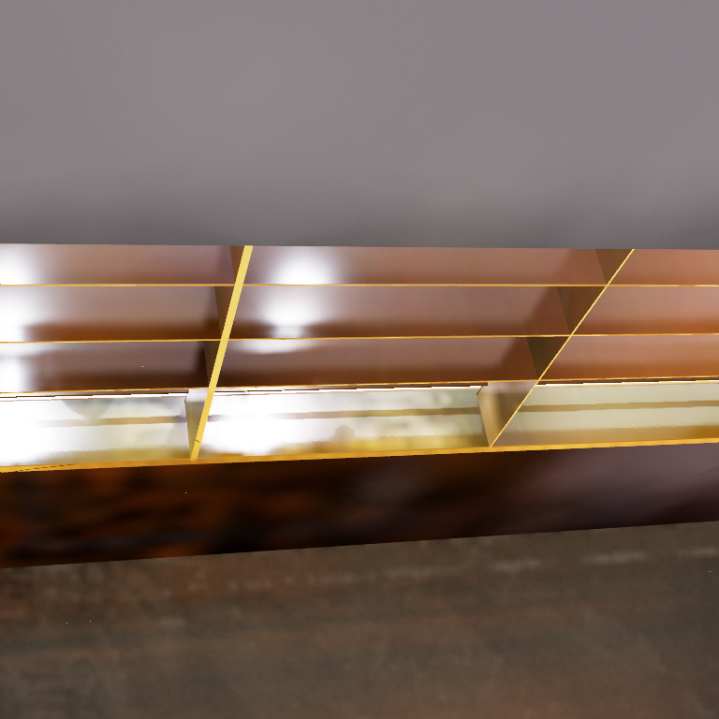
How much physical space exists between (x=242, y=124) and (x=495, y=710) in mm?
2046

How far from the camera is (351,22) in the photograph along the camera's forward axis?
1.214 m

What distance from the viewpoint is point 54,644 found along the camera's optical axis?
2.773 m

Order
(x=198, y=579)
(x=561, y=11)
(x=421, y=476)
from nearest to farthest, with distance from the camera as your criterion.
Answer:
(x=561, y=11)
(x=421, y=476)
(x=198, y=579)

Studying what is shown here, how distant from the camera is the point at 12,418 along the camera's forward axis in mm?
2123

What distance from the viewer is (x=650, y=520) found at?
3294 mm

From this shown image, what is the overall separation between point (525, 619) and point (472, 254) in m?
1.554

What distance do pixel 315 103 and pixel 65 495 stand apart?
1.482 m

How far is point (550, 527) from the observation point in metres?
3.215

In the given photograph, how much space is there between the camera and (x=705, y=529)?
11.062ft

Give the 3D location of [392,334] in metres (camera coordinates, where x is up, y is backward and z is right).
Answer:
(0.040, -1.894, 0.054)

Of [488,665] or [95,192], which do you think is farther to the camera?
[488,665]

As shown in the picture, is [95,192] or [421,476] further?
[421,476]

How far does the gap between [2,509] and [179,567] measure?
54.9 centimetres

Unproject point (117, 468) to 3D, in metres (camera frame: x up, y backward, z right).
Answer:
(-0.231, -2.463, -0.513)

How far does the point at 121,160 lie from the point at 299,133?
0.682 feet

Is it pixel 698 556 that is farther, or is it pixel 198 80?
pixel 698 556

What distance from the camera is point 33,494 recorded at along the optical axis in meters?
2.508

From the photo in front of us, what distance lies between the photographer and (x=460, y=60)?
1.289 meters

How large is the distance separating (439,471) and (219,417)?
71.5cm

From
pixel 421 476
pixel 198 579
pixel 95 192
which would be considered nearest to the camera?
pixel 95 192

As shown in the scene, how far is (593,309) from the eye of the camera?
2.021 meters

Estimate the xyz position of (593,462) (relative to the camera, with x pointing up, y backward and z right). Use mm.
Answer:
(-252, -2854, 573)
